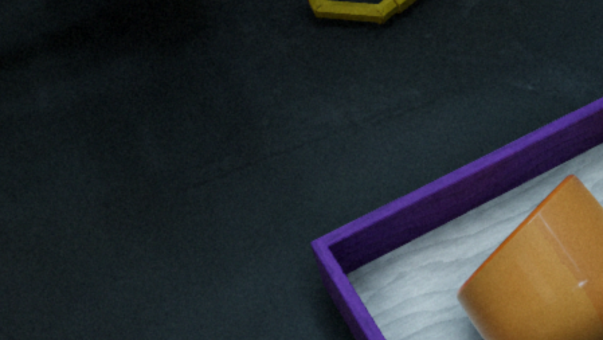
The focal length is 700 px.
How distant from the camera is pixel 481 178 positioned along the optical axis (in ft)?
0.560

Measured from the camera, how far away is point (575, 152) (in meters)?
0.181

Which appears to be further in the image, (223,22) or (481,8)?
(223,22)

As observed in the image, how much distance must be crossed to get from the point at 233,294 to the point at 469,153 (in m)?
0.076

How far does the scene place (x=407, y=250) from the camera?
17.4cm

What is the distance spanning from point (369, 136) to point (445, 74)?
3.4 centimetres

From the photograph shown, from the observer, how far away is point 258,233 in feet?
0.631

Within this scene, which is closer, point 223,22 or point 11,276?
point 11,276

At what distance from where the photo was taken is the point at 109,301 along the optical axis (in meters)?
0.187

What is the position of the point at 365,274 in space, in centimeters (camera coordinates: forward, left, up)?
(17.1, -1.6, -2.6)

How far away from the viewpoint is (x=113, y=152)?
0.739ft

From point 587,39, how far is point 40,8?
0.685 feet

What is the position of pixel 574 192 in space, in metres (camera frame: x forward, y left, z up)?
(0.134, -0.053, -0.004)

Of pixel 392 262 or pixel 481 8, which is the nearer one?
pixel 392 262

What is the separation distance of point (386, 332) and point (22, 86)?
0.167m

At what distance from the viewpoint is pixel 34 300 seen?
192 mm

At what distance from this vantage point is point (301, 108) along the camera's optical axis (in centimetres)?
22.3
